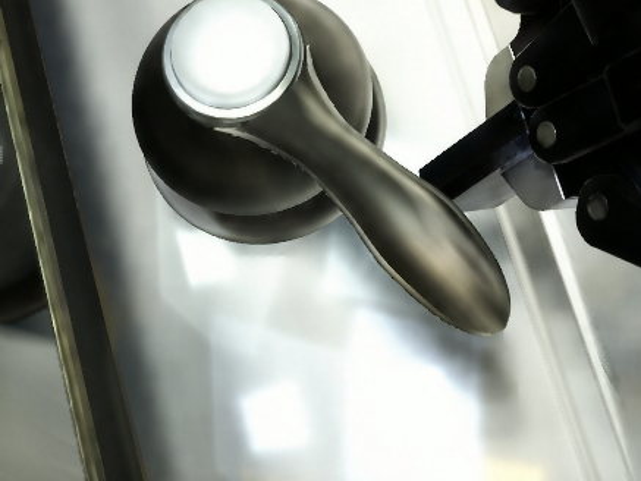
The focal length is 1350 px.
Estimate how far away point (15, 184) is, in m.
0.23
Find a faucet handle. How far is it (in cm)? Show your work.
Pixel: (283, 106)
Edges: (178, 14), (505, 279)
Size in the image = sqrt((505 - 178)^2 + (279 - 14)^2) = 421 px
Physical size: about 9.4 cm
Depth = focal length * physical size / size in the image = 1350 * 9.4 / 421 = 30.1 cm
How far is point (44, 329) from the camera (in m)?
0.22
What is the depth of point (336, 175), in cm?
28.4
